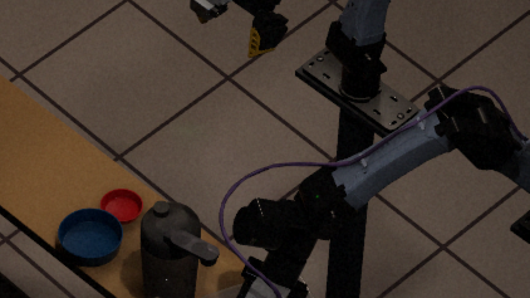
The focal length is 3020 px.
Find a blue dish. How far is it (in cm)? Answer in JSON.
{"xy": [101, 245], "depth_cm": 468.3}
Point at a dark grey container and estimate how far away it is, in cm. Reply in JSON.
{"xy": [173, 262], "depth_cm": 448.6}
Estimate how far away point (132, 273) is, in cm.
465.2
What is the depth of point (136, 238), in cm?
469.7
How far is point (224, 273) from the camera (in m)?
4.652
